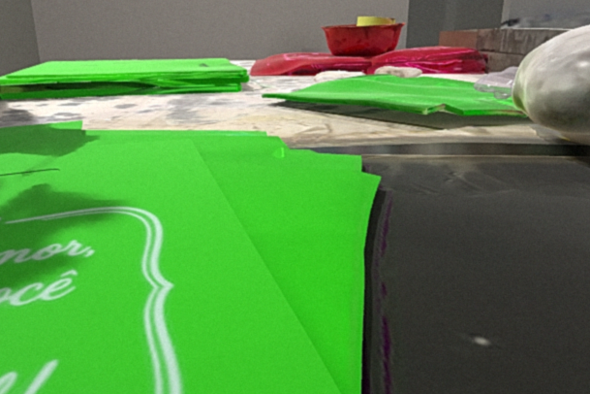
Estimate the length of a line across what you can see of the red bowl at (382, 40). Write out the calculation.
Actual size ≈ 18.2 cm
Edges: (326, 41), (397, 39)
Size in pixels = √((397 − 326)² + (41 − 39)²) = 71 px
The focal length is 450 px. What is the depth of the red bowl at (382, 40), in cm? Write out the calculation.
Depth = focal length × actual size / size in pixels = 450 × 18.2 / 71 = 115.4 cm
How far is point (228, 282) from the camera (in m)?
0.20
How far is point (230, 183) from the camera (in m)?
0.31
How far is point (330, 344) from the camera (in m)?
0.17
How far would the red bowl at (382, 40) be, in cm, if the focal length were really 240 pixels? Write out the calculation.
Depth = focal length × actual size / size in pixels = 240 × 18.2 / 71 = 61.5 cm
